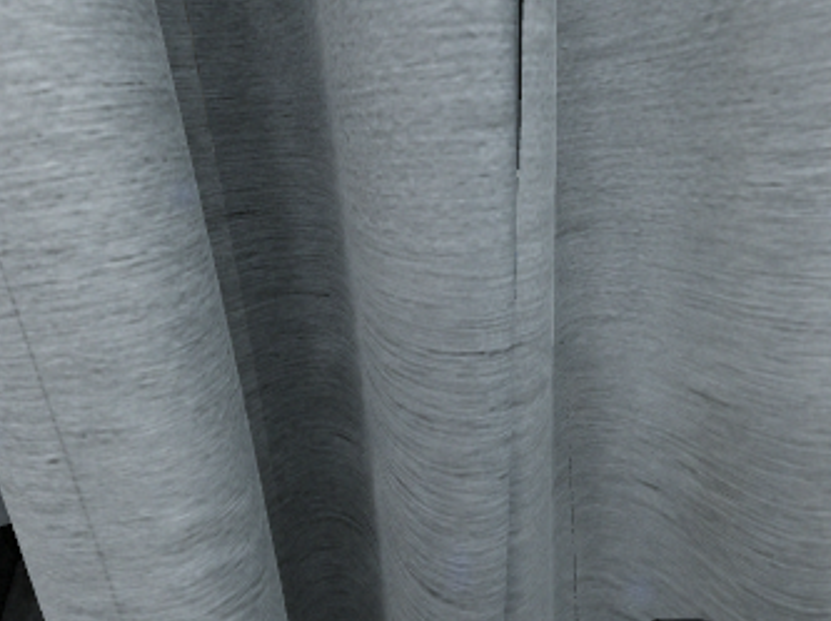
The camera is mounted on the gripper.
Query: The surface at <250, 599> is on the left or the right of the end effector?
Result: left
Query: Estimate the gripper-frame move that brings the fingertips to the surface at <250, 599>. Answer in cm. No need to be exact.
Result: 3 centimeters to the left / 7 centimeters down / 11 centimeters forward
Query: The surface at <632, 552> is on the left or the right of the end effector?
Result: right
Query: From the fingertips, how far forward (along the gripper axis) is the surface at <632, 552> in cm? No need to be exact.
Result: 19 centimeters
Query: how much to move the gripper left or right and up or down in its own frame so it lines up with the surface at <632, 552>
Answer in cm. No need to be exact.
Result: 15 centimeters to the right / 9 centimeters down
